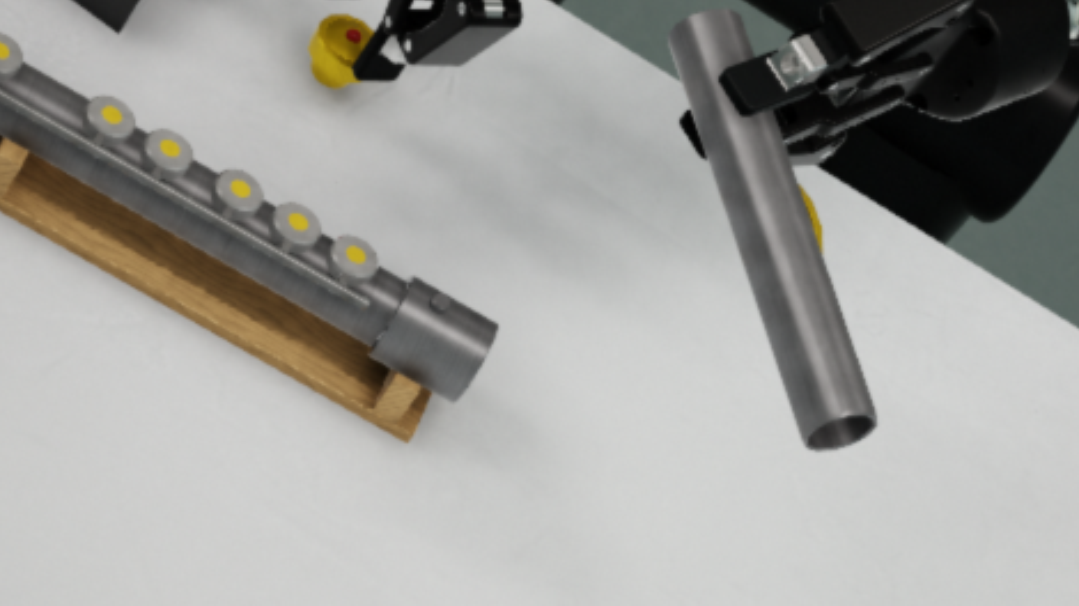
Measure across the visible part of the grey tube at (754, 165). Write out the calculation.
Real size: about 19.1 cm
Edges: (703, 11), (848, 444)
Size in the image = sqrt((848 - 703)^2 + (444 - 11)^2) = 457 px
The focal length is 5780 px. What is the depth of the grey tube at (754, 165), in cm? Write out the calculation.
Distance = focal length * real size / size in the image = 5780 * 19.1 / 457 = 241.6 cm
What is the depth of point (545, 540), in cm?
246.1
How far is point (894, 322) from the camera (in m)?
2.640
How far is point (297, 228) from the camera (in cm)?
242.6
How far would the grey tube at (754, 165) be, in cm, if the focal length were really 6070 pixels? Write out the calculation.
Distance = focal length * real size / size in the image = 6070 * 19.1 / 457 = 253.7 cm
